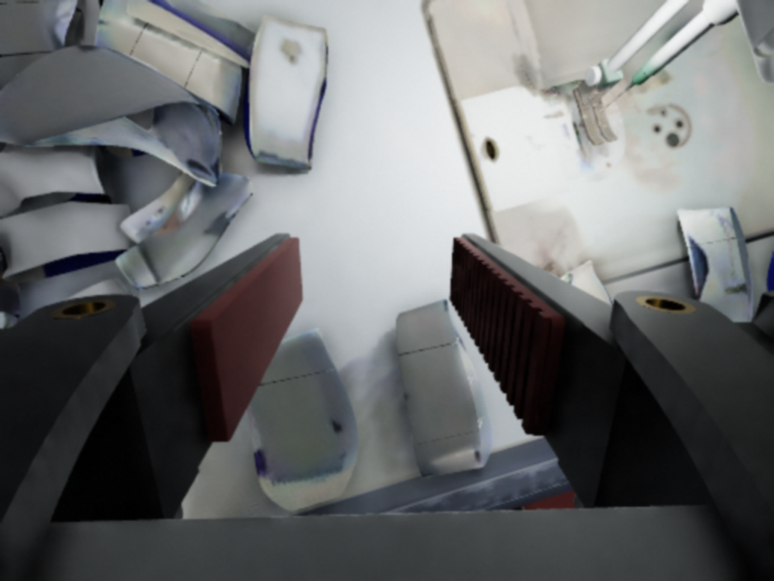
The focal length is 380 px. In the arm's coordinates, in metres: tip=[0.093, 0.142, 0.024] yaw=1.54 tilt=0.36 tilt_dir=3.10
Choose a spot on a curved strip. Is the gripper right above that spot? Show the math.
Curved strip: at (73, 247)
Where the gripper would land: (375, 285)
Offset right in the image: about -0.151 m
Offset up in the image: about 0.019 m
Image right, in the arm's axes = (cos(yaw), sin(yaw)) = (cos(1.54), sin(1.54)) = (0.031, 1.000)
Image up, in the arm's axes = (-sin(yaw), cos(yaw)) = (-1.000, 0.031)
Move = offset right * image right + offset up * image up = -0.151 * (0.031, 1.000) + 0.019 * (-1.000, 0.031) = (-0.024, -0.150) m
New position = tip + move = (0.093, 0.142) + (-0.024, -0.150) = (0.069, -0.008) m
Distance to move = sqrt((-0.024)^2 + (-0.150)^2) = 0.152 m
Lined up (within 0.02 m)? 0.152 >= 0.02, so no
